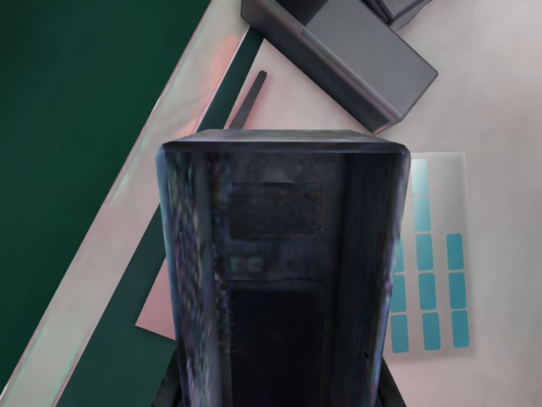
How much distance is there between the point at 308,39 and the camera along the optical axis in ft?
0.755

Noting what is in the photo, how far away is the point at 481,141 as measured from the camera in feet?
0.950

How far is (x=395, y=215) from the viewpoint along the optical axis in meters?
0.069

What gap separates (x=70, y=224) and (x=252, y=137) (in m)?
0.243

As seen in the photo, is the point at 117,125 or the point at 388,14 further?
the point at 117,125

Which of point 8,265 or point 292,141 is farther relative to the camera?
point 8,265

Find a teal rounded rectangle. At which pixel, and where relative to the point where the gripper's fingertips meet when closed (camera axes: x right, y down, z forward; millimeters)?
(457, 330), offset (164, 56, 156)

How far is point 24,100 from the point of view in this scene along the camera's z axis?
0.829 feet

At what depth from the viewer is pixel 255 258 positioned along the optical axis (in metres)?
0.118

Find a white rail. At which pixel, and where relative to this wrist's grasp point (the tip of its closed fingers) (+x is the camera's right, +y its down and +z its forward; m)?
(172, 113), offset (-0.085, -0.134, 0.142)

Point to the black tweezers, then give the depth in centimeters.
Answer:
(242, 119), 25.4 centimeters

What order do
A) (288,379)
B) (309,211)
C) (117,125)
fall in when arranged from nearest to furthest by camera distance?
(309,211) → (288,379) → (117,125)

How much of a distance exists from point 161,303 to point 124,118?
15.9cm

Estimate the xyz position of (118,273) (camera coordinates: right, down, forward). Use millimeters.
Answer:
(-123, 56, 244)

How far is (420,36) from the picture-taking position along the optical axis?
0.288 m

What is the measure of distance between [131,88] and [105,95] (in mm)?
22

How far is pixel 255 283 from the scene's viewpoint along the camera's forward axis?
12.1cm

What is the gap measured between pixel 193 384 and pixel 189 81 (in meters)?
0.237

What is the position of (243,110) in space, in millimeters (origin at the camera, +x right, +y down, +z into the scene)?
(-24, -78, 255)

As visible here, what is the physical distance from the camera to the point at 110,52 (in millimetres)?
263
